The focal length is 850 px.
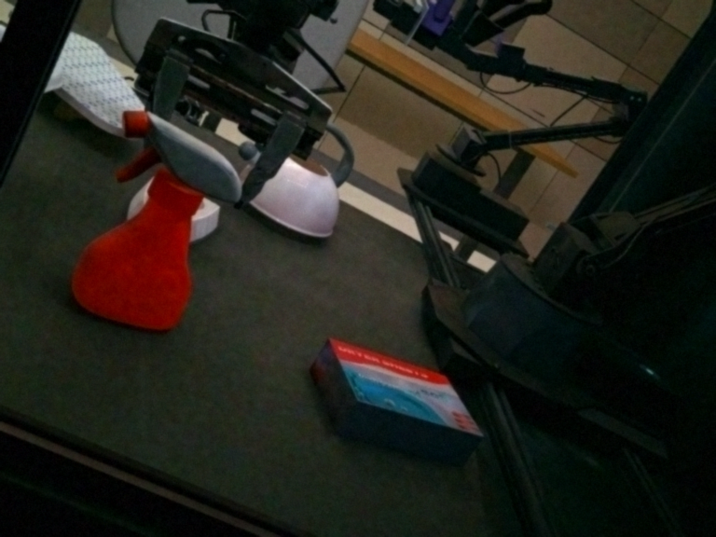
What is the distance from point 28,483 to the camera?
42.7 cm

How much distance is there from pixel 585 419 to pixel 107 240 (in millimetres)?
502

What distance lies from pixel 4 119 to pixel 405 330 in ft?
1.85

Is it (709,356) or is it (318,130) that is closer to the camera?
(318,130)

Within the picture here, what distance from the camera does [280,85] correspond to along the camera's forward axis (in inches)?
26.27

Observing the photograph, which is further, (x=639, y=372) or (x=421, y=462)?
(x=639, y=372)

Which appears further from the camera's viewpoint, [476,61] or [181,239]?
[476,61]

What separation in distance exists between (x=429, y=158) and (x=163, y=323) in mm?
812

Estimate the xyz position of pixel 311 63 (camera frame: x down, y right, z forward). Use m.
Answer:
(-0.407, -0.092, 1.697)

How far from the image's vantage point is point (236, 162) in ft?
3.49

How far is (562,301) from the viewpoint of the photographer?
845mm

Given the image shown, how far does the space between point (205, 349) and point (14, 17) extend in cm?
32.8

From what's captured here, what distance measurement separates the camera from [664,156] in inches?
42.54

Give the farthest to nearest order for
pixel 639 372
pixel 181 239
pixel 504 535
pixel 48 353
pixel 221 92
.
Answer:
pixel 639 372
pixel 221 92
pixel 504 535
pixel 181 239
pixel 48 353

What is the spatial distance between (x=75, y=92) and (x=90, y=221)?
208 millimetres

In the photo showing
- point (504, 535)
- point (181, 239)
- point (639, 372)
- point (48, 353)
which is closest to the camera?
point (48, 353)

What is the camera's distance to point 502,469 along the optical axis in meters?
0.71

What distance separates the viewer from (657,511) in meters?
0.77

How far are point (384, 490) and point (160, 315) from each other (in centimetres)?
19.9

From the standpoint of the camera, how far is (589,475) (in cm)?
80.6

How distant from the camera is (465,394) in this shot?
0.82 m

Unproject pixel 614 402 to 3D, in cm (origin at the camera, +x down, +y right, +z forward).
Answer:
(14.0, 27.0, 89.5)

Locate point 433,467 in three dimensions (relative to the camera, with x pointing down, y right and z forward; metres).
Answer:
(0.153, 0.058, 0.656)
